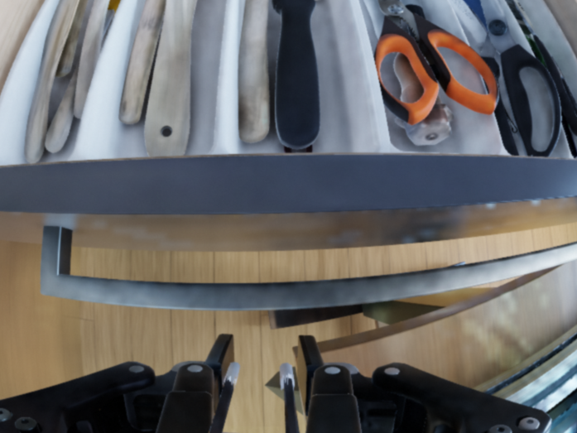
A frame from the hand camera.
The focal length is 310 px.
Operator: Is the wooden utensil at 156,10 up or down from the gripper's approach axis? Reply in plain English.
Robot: In the end effector's frame, the vertical direction toward the wooden utensil at 156,10 is up.
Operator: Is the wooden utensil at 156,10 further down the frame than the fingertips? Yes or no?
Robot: No.
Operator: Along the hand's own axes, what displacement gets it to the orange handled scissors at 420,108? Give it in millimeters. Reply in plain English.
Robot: In the end effector's frame, the offset from the fingertips to the orange handled scissors at 420,108 is 93 millimetres to the right, 129 millimetres up and 28 millimetres forward.
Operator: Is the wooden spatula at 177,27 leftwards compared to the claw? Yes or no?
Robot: Yes.
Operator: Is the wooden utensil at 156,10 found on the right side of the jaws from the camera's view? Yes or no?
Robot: No.
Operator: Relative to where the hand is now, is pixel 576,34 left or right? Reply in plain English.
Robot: Confirmed: right.
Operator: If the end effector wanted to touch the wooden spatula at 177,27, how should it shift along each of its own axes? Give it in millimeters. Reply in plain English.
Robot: You'd move 71 millimetres to the left, 209 millimetres up and 58 millimetres forward.
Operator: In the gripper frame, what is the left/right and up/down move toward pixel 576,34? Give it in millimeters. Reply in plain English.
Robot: The in-plane displacement from the gripper axis to pixel 576,34 amounts to 353 millimetres to the right and 259 millimetres up.
